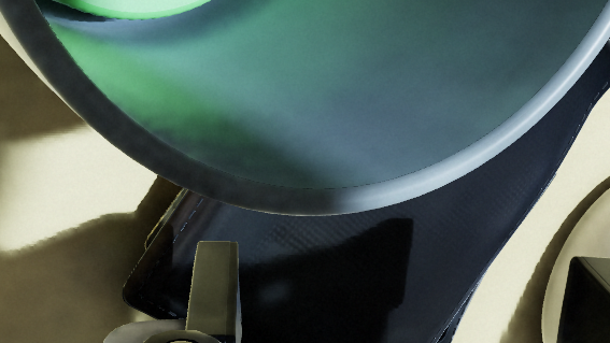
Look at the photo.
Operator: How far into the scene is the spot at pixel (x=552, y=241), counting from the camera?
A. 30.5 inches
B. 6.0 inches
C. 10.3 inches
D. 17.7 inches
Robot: C
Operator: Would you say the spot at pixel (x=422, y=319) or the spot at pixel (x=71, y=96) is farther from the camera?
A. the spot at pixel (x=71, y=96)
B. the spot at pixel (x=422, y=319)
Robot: B
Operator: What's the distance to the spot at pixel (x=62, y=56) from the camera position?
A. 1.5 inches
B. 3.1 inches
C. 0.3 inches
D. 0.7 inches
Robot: B
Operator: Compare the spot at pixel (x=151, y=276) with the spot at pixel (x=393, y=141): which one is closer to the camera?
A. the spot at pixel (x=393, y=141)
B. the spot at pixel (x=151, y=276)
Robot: A
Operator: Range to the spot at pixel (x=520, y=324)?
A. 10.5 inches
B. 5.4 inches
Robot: A
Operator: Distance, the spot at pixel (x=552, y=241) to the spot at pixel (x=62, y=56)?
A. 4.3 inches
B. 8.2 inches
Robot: B
